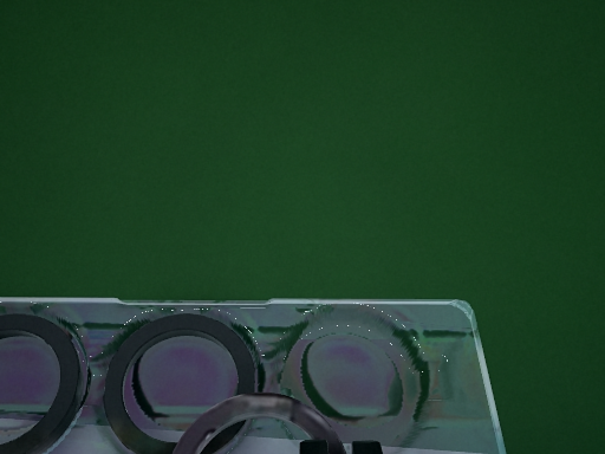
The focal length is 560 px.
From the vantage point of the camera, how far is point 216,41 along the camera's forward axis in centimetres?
33.6

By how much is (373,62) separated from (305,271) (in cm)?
15.2

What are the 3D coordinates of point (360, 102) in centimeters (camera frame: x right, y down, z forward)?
(3.4, -7.1, 32.2)

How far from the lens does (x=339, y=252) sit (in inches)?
10.47

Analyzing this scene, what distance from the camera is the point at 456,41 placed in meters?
0.360

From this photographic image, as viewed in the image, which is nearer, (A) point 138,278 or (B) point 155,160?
(A) point 138,278

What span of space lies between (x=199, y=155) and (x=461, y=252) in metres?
0.140

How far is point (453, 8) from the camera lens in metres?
0.379

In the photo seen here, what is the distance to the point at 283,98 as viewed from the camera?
1.039 ft

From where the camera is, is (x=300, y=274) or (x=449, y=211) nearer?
(x=300, y=274)

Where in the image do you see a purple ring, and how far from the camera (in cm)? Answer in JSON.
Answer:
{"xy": [231, 409], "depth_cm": 17.8}

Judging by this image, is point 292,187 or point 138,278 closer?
point 138,278

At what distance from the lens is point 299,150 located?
0.297 metres

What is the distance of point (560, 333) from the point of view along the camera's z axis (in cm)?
25.5

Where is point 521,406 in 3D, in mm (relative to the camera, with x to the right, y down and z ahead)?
(92, 75, 235)

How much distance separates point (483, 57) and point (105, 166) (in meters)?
0.239

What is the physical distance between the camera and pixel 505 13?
0.383 m

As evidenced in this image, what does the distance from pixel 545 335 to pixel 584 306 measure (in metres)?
0.027
